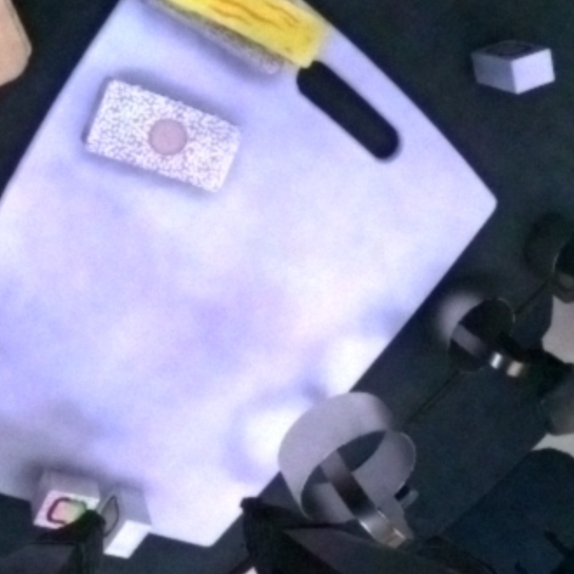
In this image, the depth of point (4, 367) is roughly 11.5 inches.
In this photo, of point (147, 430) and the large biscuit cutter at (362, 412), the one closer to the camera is the large biscuit cutter at (362, 412).
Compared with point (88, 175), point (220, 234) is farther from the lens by 1.8 inches.
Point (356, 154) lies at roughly 12.9 inches from the camera.
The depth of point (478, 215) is 15.2 inches.
